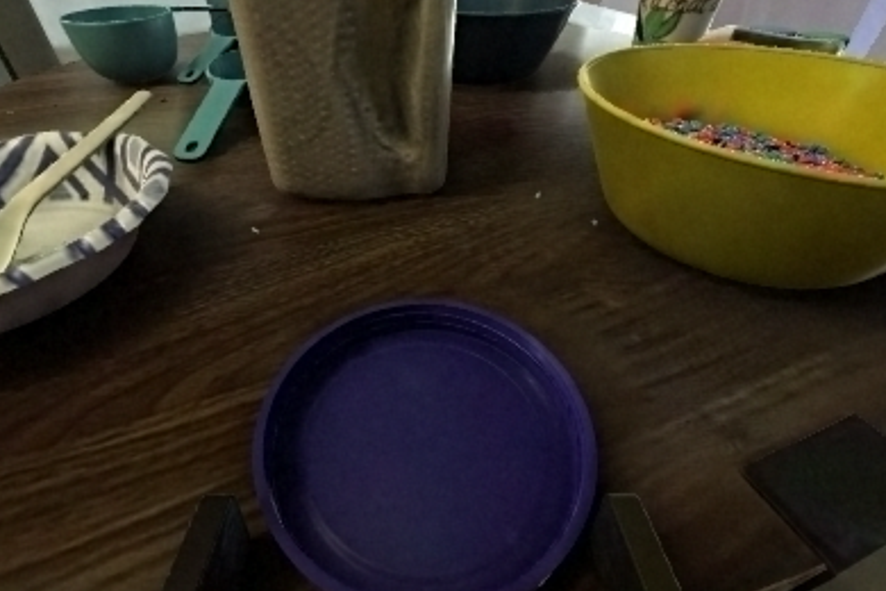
the yellow bowl at (766, 221) forward distance from tips along the approach axis: 0.064 m.
forward fingertip travel left to the large teal measuring cup at (121, 39): 0.351 m.
jaw tip to the spot at pixel (198, 246) distance: 0.157 m.
Vertical direction from the tool axis to the large teal measuring cup at (121, 39) in wrist view: Up.
shift to point the jaws at the yellow bowl at (766, 221): Right: 0.120 m and up: 0.041 m.
Aim at the spot at pixel (766, 92) image vertical direction: Up.
gripper line to the spot at pixel (816, 89), vertical (wrist cam): Up: 0.065 m.
L/R of the large teal measuring cup at (121, 39) w.r.t. gripper: Left.
